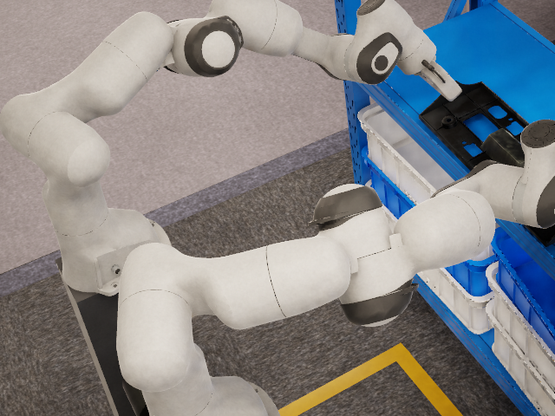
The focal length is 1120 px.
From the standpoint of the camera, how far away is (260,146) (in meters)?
3.715

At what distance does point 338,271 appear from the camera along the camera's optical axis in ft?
5.238

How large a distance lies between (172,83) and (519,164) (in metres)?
2.049

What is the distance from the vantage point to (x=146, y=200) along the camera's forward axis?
3.590m

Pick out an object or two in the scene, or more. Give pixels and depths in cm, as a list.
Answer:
- white bin [522, 367]: 249.5 cm

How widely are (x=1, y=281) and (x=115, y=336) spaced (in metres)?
1.230

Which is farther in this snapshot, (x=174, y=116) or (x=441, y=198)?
(x=174, y=116)

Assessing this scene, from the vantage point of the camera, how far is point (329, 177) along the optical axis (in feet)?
11.682

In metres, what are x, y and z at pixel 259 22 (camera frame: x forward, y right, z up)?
(2.128, -0.034, 0.354)

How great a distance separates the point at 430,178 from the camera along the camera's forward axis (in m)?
2.731

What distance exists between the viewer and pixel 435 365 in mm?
2961

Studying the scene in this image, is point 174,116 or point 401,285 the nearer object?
point 401,285

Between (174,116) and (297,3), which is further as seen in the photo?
(297,3)

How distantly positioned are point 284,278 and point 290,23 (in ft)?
2.404

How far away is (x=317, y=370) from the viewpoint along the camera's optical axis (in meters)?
2.999

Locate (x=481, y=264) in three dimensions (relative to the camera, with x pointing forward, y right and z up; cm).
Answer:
(248.5, 45.4, -12.6)

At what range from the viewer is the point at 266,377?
3005 millimetres

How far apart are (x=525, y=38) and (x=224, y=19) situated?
0.877 meters
